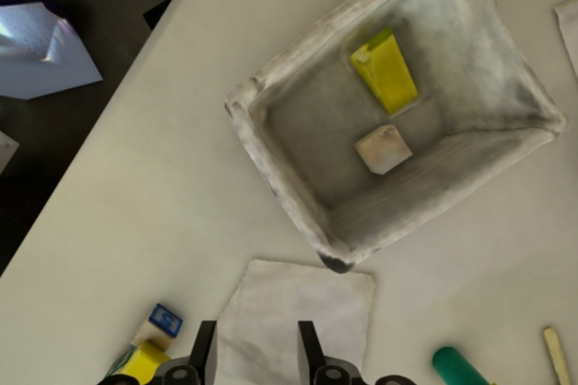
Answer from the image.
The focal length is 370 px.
At what distance from the camera does the green cylinder block at (450, 371) appear in cm?
Answer:
Roughly 31 cm from the viewpoint.
Please tell me whether the wooden utensil at (554, 346) or the pale cube at (390, 148) is farther from the camera.
Answer:
The wooden utensil.
For a two-finger grasp, how wide is the pale cube at (390, 148) in cm?
Answer:
Somewhere near 4 cm.
